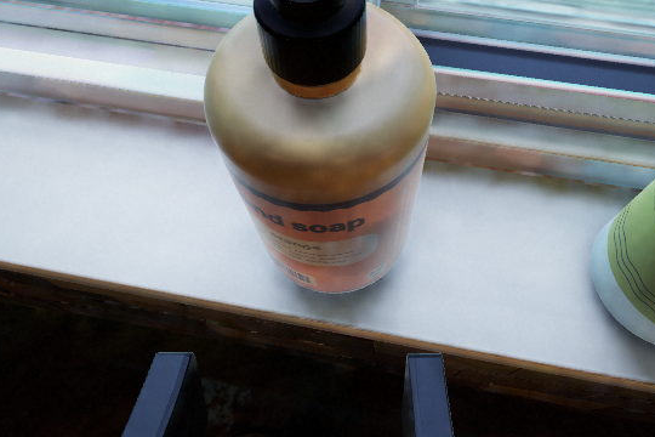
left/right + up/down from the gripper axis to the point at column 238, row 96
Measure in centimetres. left by 2.0 and up by 4.4
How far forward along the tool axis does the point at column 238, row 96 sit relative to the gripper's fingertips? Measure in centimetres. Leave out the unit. 5.0
